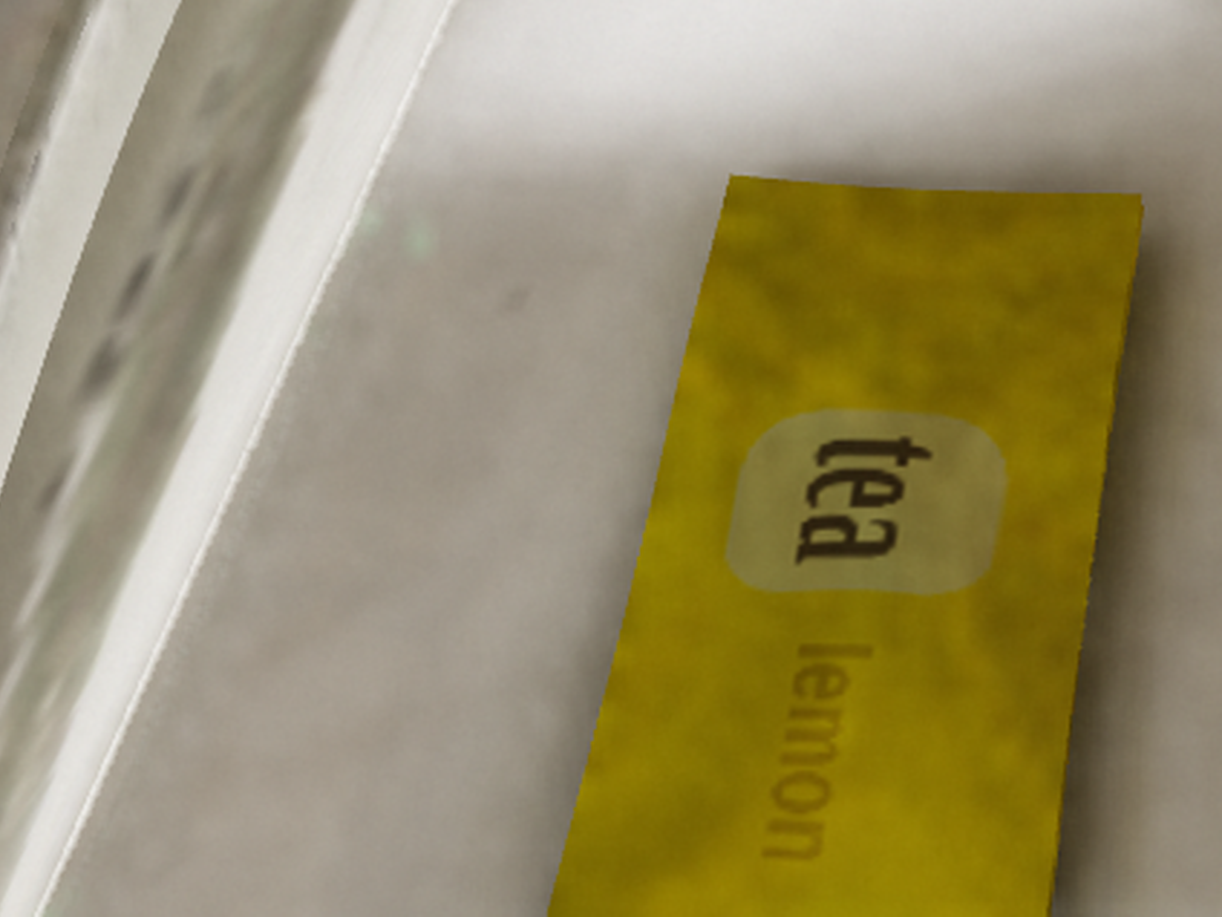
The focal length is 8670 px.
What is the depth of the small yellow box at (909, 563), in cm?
52.4
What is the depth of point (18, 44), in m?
0.587
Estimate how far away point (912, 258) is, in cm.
53.4
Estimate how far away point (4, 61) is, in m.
0.586
